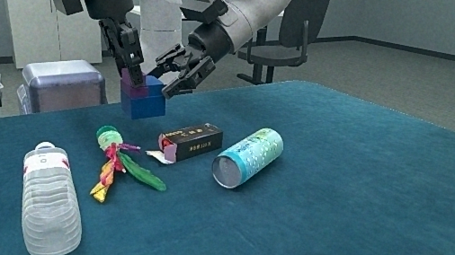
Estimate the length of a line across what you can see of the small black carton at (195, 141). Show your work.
Real size ≈ 14.4 cm
Opposite edges: (146, 152), (222, 136)
Apparent size = √((222 - 146)² + (152 - 136)²) = 78 px
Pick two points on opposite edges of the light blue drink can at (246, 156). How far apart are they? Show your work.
Real size ≈ 5.6 cm
Opposite edges: (237, 142), (257, 172)
Apparent size = √((257 - 237)² + (172 - 142)²) = 36 px
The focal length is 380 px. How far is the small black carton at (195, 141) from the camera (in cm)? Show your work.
Distance = focal length · real size / apparent size = 380 · 14.4 / 78 = 70.2 cm
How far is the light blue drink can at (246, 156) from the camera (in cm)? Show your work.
Distance = focal length · real size / apparent size = 380 · 5.6 / 36 = 59.1 cm
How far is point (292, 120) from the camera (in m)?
0.856
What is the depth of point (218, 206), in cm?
53.3
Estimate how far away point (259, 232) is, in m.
0.483
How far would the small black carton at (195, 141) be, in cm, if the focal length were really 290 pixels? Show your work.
Distance = focal length · real size / apparent size = 290 · 14.4 / 78 = 53.5 cm
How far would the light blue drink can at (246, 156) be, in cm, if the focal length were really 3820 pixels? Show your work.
Distance = focal length · real size / apparent size = 3820 · 5.6 / 36 = 594.2 cm
